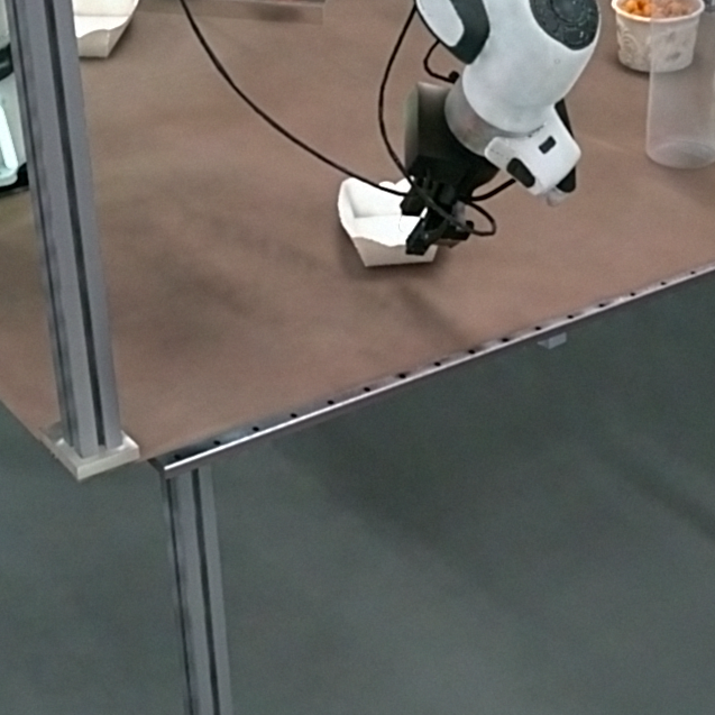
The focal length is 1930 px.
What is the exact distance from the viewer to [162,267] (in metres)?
2.022

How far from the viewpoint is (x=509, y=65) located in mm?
1663

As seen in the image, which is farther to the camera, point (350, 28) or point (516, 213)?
point (350, 28)

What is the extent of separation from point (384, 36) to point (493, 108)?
887 millimetres

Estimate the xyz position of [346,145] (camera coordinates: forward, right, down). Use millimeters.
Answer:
(2274, -13, -249)

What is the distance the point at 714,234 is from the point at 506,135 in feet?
1.347

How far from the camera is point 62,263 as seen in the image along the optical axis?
62.82 inches

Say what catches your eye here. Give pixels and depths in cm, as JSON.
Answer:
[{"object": "clear bottle", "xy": [687, 49], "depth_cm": 211.3}]

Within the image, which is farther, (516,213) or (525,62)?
(516,213)

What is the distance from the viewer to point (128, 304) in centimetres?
195.6

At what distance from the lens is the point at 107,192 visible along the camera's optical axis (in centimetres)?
218.2

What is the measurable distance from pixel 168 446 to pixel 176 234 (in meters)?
0.419

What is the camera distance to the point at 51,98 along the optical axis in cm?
152.6

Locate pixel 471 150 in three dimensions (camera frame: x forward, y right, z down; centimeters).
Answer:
(177.1, 10.5, -18.9)

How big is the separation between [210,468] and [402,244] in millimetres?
312

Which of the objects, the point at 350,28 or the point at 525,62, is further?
the point at 350,28

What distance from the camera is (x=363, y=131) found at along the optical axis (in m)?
2.306

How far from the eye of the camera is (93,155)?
89.35 inches
